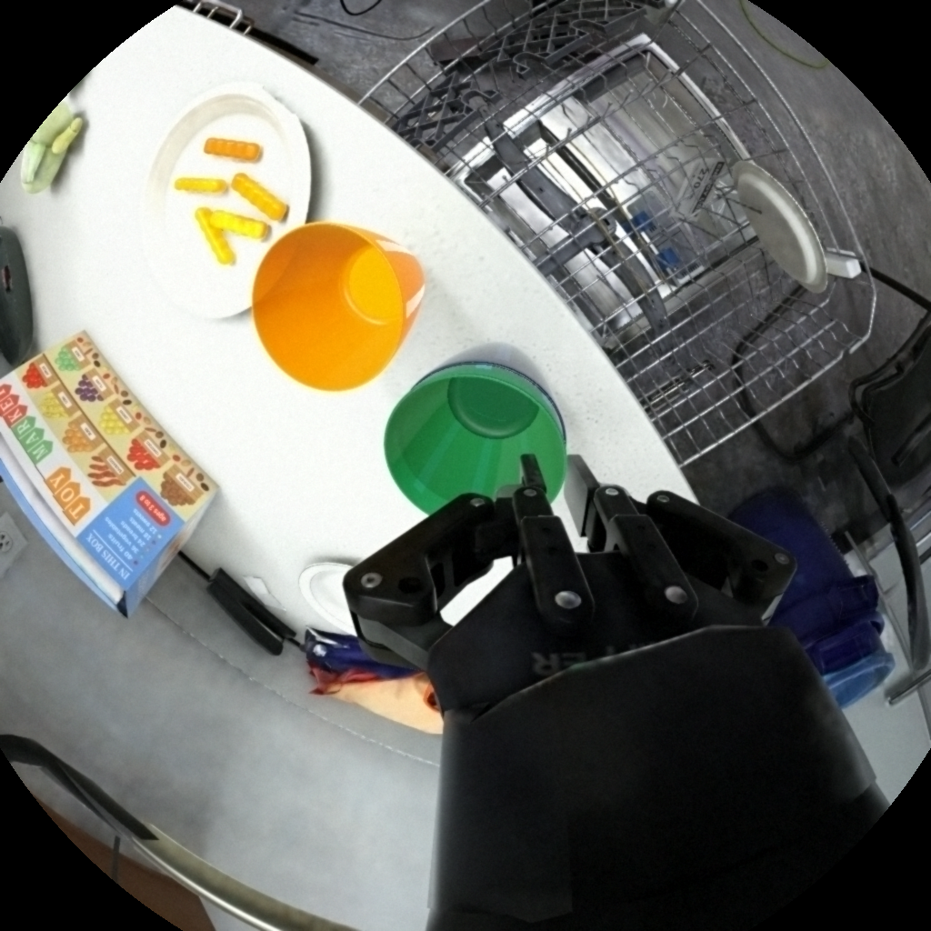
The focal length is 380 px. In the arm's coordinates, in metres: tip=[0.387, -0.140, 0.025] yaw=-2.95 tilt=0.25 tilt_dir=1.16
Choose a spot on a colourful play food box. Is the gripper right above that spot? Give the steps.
Colourful play food box: pixel (109, 510)
Where the gripper would land: (549, 464)
Offset right in the image ≈ -0.373 m
Offset up in the image ≈ -0.059 m
Image right, in the arm's axes = (cos(yaw), sin(yaw)) = (cos(-2.95), sin(-2.95)) = (-0.982, -0.190)
Image up, in the arm's axes = (-sin(yaw), cos(yaw)) = (0.190, -0.982)
Move = offset right × image right + offset up × image up = -0.373 × (-0.982, -0.190) + (-0.059) × (0.190, -0.982) = (0.355, 0.129) m
Target = tip + move = (0.387, -0.140) + (0.355, 0.129) = (0.742, -0.011) m
Length of the move = √(0.355² + 0.129²) = 0.378 m
Lined up (within 0.02 m)? 0.378 ≥ 0.02, so no
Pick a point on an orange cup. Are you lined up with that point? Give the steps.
Orange cup: pixel (351, 309)
Where the gripper would land: (549, 464)
Offset right in the image ≈ -0.120 m
Offset up in the image ≈ 0.062 m
Image right, in the arm's axes = (cos(yaw), sin(yaw)) = (cos(-2.95), sin(-2.95)) = (-0.982, -0.190)
Image up, in the arm's axes = (-sin(yaw), cos(yaw)) = (0.190, -0.982)
Move = offset right × image right + offset up × image up = -0.120 × (-0.982, -0.190) + 0.062 × (0.190, -0.982) = (0.130, -0.038) m
Target = tip + move = (0.387, -0.140) + (0.130, -0.038) = (0.517, -0.178) m
Length of the move = √(0.130² + (-0.038)²) = 0.135 m
Lined up (within 0.02 m)? 0.135 ≥ 0.02, so no
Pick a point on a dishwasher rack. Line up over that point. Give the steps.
Dishwasher rack: pixel (582, 225)
Where the gripper would land: (549, 464)
Offset right in the image ≈ 0.045 m
Offset up in the image ≈ 0.122 m
Image right, in the arm's axes = (cos(yaw), sin(yaw)) = (cos(-2.95), sin(-2.95)) = (-0.982, -0.190)
Image up, in the arm's axes = (-sin(yaw), cos(yaw)) = (0.190, -0.982)
Move = offset right × image right + offset up × image up = 0.045 × (-0.982, -0.190) + 0.122 × (0.190, -0.982) = (-0.021, -0.128) m
Target = tip + move = (0.387, -0.140) + (-0.021, -0.128) = (0.366, -0.268) m
Length of the move = √((-0.021)² + (-0.128)²) = 0.130 m
Lined up already (within 0.02 m)? 0.130 ≥ 0.02, so no
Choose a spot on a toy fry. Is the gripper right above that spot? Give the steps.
Toy fry: pixel (256, 230)
Where the gripper would land: (549, 464)
Offset right in the image ≈ -0.184 m
Offset up in the image ≈ 0.125 m
Image right, in the arm's axes = (cos(yaw), sin(yaw)) = (cos(-2.95), sin(-2.95)) = (-0.982, -0.190)
Image up, in the arm's axes = (-sin(yaw), cos(yaw)) = (0.190, -0.982)
Move = offset right × image right + offset up × image up = -0.184 × (-0.982, -0.190) + 0.125 × (0.190, -0.982) = (0.204, -0.088) m
Target = tip + move = (0.387, -0.140) + (0.204, -0.088) = (0.591, -0.228) m
Length of the move = √(0.204² + (-0.088)²) = 0.222 m
Lined up (within 0.02 m)? 0.222 ≥ 0.02, so no
